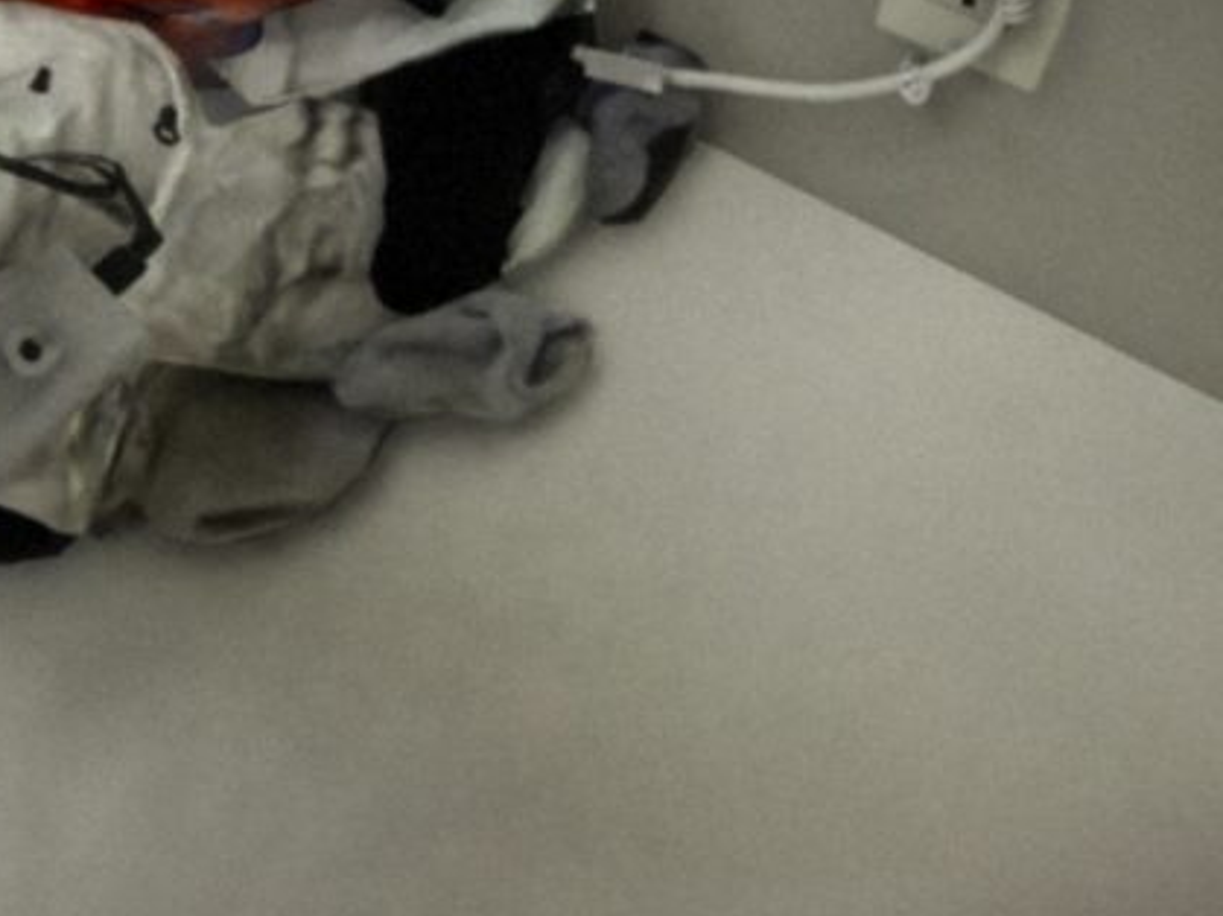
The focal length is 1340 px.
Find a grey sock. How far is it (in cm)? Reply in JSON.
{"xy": [305, 441], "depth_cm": 52.9}
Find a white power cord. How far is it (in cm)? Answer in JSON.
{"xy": [614, 68], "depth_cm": 56.6}
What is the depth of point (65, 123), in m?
0.479
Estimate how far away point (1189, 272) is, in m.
0.526
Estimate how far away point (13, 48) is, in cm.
46.2
